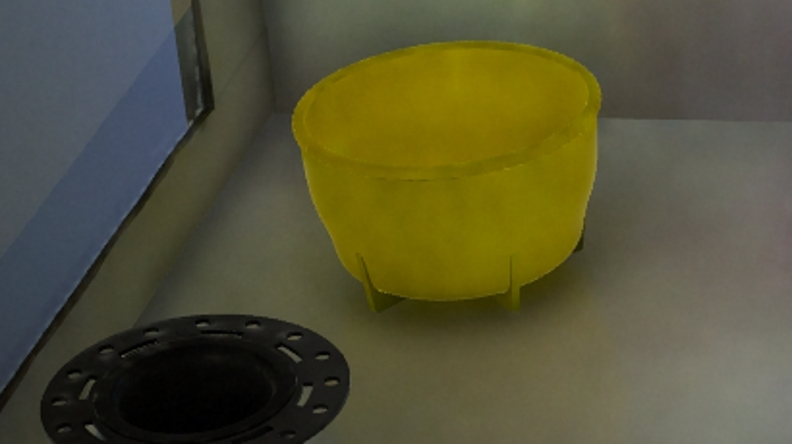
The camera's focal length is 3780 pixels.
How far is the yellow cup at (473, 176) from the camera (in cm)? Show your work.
Actual span ≈ 5.4 cm
Edges: (305, 176), (594, 176)
Apparent span = 594 - 305 = 289 px
Distance from the camera = focal length · actual span / apparent span = 3780 · 5.4 / 289 = 70.6 cm
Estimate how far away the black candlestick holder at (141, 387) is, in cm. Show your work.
Actual span ≈ 4.1 cm
Edges: (52, 379), (351, 379)
Apparent span = 351 - 52 = 299 px
Distance from the camera = focal length · actual span / apparent span = 3780 · 4.1 / 299 = 51.8 cm
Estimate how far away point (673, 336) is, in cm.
69.9
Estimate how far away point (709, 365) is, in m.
0.687
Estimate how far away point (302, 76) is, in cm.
80.1
